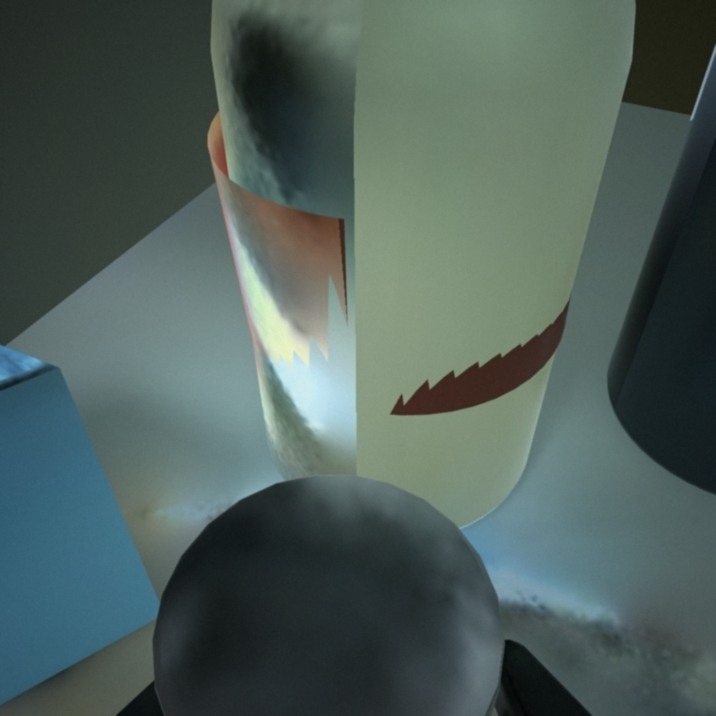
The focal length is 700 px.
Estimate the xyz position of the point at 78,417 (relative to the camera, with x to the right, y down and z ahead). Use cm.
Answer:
(-4.3, 0.9, 10.9)

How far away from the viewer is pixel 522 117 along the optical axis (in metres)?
0.095

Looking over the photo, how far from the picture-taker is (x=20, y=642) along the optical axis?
0.436 feet

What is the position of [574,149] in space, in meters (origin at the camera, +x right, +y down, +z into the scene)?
(0.032, -0.031, 0.105)

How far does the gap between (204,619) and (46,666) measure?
0.114 metres

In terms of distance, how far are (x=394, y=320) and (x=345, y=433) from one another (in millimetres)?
33

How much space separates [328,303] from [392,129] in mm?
34

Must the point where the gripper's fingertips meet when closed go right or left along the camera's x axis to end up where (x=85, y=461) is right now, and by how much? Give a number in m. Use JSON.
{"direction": "left", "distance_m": 0.043}

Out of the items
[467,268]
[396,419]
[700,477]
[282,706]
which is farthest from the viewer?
[700,477]

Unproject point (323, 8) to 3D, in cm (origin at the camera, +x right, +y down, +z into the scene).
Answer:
(-0.4, -4.5, 9.1)

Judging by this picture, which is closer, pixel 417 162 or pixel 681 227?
pixel 417 162

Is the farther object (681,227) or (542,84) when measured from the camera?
(681,227)

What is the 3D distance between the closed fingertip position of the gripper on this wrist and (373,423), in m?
0.054

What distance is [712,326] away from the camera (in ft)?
0.493

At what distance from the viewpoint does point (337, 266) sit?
0.113 metres

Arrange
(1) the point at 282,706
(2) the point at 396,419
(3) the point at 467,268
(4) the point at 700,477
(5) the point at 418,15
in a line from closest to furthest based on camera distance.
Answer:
(1) the point at 282,706
(5) the point at 418,15
(3) the point at 467,268
(2) the point at 396,419
(4) the point at 700,477

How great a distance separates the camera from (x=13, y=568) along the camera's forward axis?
12.0 centimetres

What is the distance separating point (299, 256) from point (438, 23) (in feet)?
0.138

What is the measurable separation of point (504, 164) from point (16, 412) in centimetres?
7.8

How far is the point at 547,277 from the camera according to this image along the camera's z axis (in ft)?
0.398

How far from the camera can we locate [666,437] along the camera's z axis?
6.84 inches

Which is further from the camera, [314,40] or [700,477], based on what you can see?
[700,477]

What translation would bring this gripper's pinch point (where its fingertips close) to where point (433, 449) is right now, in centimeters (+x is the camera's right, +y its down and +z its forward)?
(1.6, -2.5, 5.0)

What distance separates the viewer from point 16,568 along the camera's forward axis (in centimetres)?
12.0

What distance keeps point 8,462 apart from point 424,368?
0.225 ft

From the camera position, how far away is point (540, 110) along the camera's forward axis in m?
0.096

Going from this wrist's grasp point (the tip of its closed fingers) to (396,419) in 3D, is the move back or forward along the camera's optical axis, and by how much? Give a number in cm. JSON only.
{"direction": "forward", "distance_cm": 4.3}
